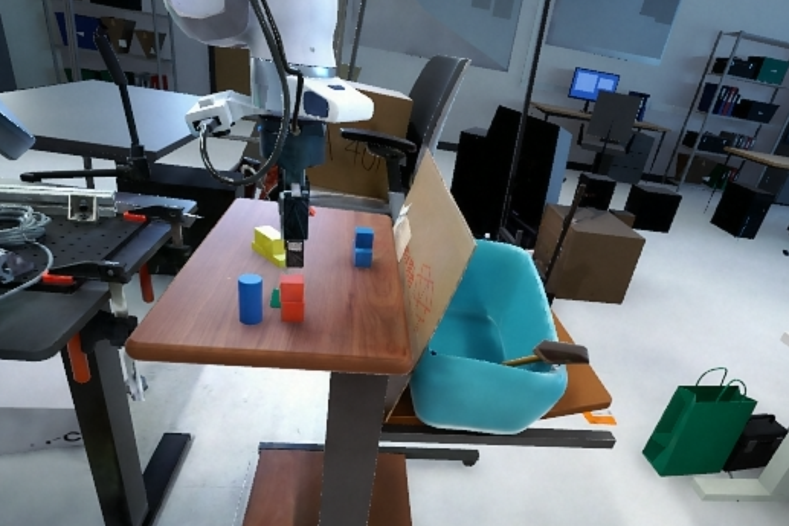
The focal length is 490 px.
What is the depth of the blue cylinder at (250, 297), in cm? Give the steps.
Actual size ≈ 6.5 cm
Edge pixels: (250, 274), (250, 324)
Size in pixels = 324 - 274 = 50 px
Distance from the camera = focal length * actual size / size in pixels = 490 * 6.5 / 50 = 63.7 cm
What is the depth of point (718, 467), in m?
1.660
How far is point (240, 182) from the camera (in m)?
0.410
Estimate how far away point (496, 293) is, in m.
1.023
